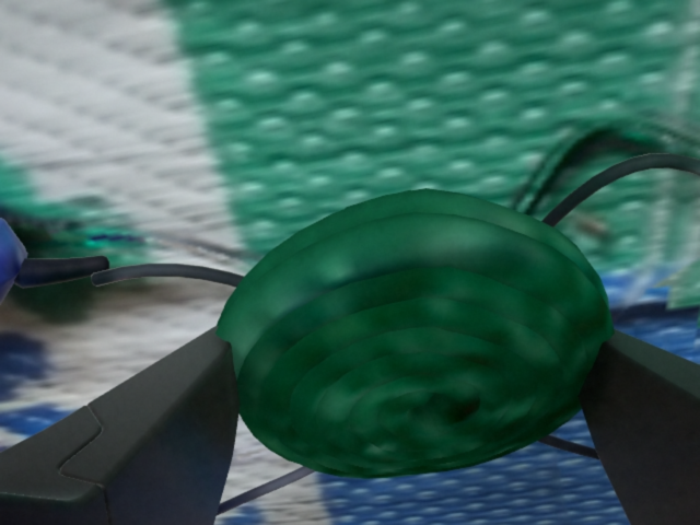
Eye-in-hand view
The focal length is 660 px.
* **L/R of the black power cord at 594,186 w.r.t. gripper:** right
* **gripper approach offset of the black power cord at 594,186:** 45 mm
